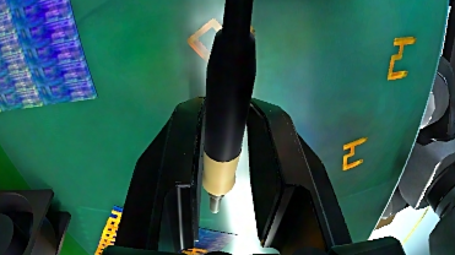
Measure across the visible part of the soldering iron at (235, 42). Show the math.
Physical size ≈ 1.1 cm
Opposite edges: (213, 41), (254, 43)
Size in the image = √((254 − 213)² + (43 − 41)²) = 41 px
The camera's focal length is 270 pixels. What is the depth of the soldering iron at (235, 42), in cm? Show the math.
Depth = focal length × physical size / size in the image = 270 × 1.1 / 41 = 7.2 cm
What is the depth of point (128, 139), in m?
0.188
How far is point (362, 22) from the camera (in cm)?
16.1
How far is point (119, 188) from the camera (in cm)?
21.4
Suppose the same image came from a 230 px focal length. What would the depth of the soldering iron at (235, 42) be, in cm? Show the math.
Depth = focal length × physical size / size in the image = 230 × 1.1 / 41 = 6.2 cm
